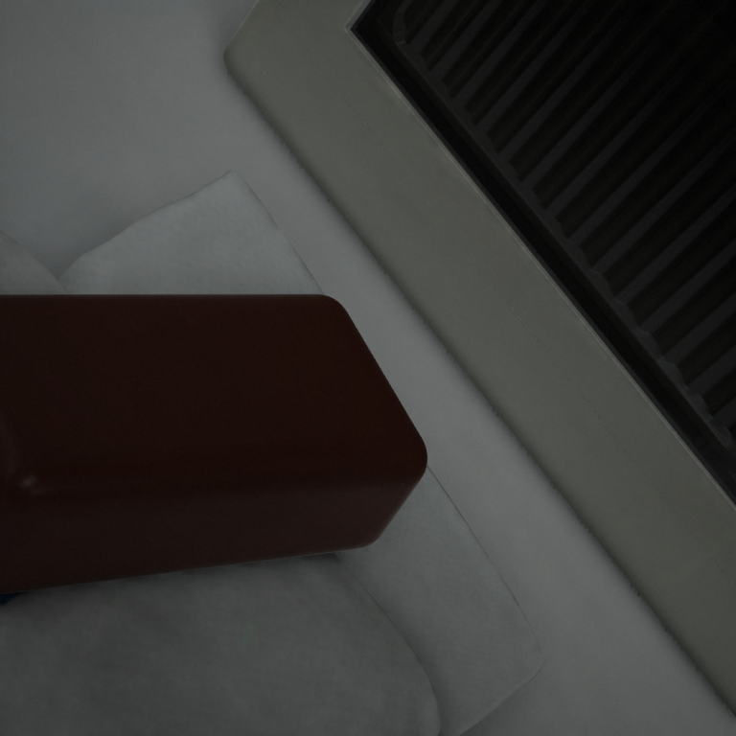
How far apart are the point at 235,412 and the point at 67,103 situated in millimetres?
190

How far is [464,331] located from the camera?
477 millimetres

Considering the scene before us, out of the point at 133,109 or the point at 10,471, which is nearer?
the point at 10,471

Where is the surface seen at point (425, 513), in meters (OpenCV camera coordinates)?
(0.014, 0.036, 0.377)

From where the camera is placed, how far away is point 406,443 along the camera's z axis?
31.7cm

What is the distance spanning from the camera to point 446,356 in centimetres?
48.2

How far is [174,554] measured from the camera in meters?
0.298

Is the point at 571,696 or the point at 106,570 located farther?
the point at 571,696

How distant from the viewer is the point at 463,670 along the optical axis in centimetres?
35.9

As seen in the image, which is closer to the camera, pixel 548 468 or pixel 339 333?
pixel 339 333

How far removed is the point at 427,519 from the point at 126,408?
4.41 inches

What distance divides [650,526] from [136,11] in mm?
240

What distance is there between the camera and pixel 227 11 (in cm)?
53.7

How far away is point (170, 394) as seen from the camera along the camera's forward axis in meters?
0.295

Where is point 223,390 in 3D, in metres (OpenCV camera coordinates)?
(-0.029, 0.005, 0.303)

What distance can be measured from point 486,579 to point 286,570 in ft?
0.234

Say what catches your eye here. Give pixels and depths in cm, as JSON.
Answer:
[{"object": "reddish-brown box", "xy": [273, 393], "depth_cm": 30.9}]

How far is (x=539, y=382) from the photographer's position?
0.465 meters
